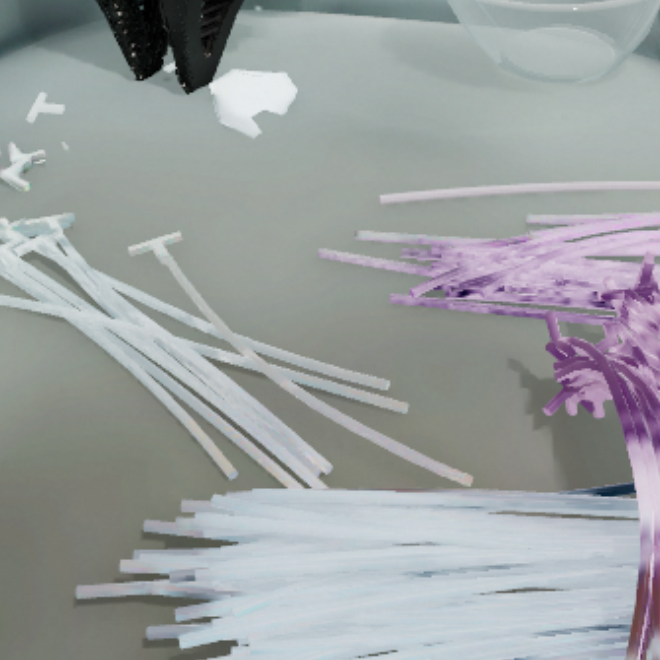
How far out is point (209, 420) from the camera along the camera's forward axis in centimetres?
38.0

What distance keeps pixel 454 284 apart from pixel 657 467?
12.4cm

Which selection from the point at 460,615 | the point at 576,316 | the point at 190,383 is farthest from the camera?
the point at 576,316

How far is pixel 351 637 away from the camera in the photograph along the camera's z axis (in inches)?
12.24

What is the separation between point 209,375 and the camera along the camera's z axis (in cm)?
38.7

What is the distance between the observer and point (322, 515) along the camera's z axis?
325mm

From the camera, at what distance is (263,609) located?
317mm

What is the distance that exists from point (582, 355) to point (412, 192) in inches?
4.96

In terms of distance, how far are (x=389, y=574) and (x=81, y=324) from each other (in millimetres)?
144

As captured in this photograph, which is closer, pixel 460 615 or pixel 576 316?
pixel 460 615

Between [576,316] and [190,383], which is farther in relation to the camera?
[576,316]

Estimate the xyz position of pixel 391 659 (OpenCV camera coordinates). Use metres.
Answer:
(0.015, 0.078, 0.310)

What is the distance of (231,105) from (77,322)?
0.465ft

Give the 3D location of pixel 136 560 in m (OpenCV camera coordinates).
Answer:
(-0.048, 0.058, 0.327)

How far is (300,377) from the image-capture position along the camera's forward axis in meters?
0.390

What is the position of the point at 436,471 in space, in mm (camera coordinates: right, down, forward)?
(30, 39, 360)

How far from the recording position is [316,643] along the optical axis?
1.018 ft

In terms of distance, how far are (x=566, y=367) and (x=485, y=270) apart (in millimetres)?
71

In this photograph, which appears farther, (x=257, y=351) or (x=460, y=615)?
(x=257, y=351)

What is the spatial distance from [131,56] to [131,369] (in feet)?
0.578

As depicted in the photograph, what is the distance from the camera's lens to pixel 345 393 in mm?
386

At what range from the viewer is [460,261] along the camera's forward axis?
428 mm

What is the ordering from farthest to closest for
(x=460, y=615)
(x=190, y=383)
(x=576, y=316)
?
1. (x=576, y=316)
2. (x=190, y=383)
3. (x=460, y=615)
